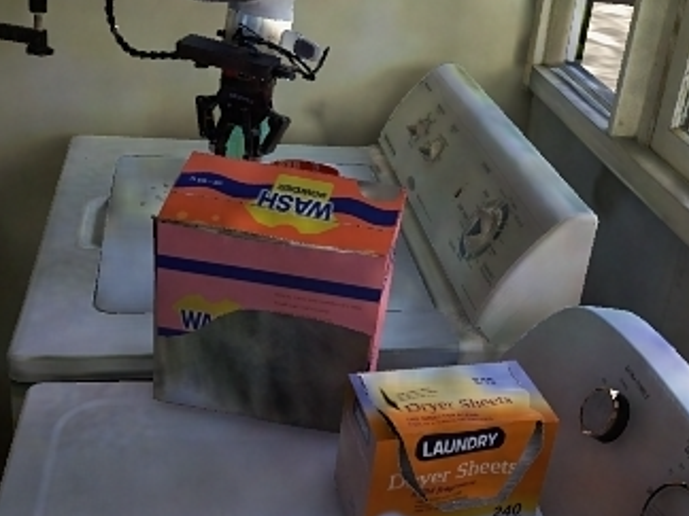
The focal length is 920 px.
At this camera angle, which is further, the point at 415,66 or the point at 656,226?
the point at 415,66

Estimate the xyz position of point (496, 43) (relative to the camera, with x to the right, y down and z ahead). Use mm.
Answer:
(299, -419, 1755)

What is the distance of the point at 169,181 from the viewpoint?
1.516 m

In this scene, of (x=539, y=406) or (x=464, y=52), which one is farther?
(x=464, y=52)

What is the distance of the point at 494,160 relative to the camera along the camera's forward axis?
1.331m

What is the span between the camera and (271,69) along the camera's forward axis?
116.3cm

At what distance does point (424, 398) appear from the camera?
2.750ft

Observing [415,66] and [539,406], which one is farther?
[415,66]

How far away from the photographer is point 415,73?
1.762 m

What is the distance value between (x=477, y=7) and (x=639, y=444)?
1.098 metres

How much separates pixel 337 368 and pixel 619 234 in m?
0.680

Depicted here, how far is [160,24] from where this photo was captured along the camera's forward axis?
1655 mm

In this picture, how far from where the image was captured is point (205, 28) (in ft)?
5.476

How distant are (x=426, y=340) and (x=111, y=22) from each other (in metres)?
0.599

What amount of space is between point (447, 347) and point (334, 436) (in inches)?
9.41

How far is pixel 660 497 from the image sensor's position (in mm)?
760

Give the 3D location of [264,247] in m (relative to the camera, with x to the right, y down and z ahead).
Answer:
(-0.074, -0.011, 0.906)

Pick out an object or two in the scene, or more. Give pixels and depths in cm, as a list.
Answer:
- washing powder box (275, 270): 91.6 cm
- orange container (488, 474): 84.3 cm
